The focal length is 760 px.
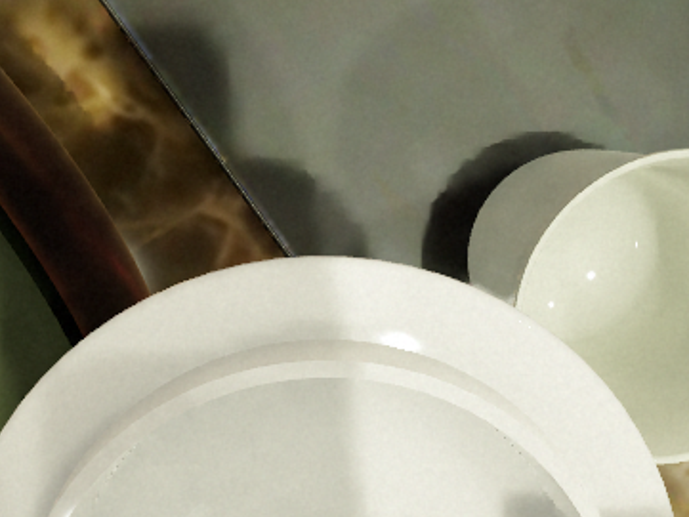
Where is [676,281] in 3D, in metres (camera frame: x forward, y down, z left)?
(0.275, 0.009, -0.120)

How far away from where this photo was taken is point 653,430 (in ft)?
0.73

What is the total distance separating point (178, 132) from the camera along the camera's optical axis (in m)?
0.29

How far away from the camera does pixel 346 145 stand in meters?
0.29

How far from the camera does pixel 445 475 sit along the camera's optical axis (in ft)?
0.35

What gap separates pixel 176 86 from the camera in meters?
0.28

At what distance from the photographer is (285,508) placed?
11.0 centimetres

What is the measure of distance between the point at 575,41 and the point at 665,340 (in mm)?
113

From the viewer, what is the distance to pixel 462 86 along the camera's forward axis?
285mm

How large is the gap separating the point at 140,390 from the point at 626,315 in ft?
0.78

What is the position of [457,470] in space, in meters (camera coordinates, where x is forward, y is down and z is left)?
(0.106, 0.030, -0.016)

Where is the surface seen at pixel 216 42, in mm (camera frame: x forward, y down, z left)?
(277, -76, 45)

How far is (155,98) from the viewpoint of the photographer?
0.936 feet

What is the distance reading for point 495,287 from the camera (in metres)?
0.23
